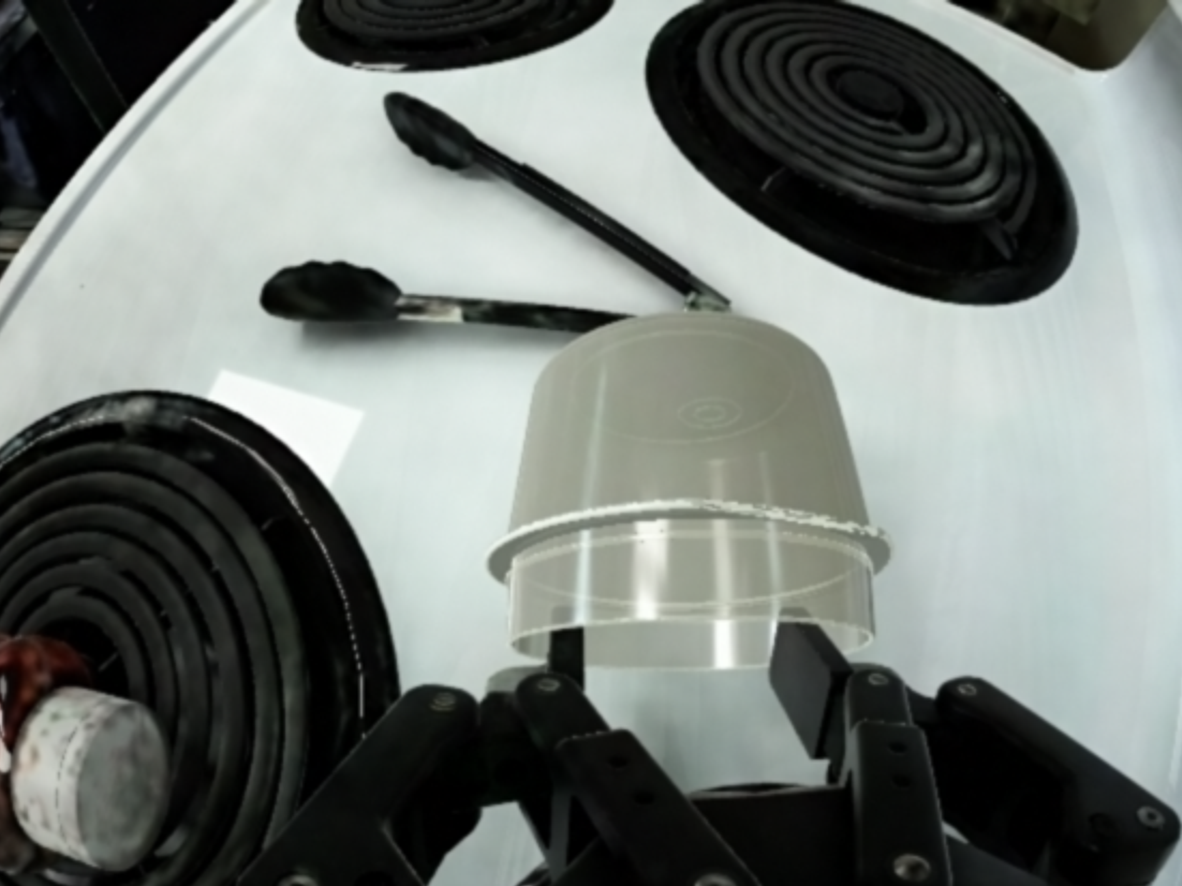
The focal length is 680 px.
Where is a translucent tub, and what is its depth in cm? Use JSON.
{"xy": [668, 434], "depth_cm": 12.3}
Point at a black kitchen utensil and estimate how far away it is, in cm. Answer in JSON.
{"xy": [378, 294], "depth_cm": 21.7}
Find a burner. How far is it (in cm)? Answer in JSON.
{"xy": [837, 131], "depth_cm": 25.9}
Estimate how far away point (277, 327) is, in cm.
24.4
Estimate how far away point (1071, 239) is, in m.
0.251
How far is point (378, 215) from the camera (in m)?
0.259
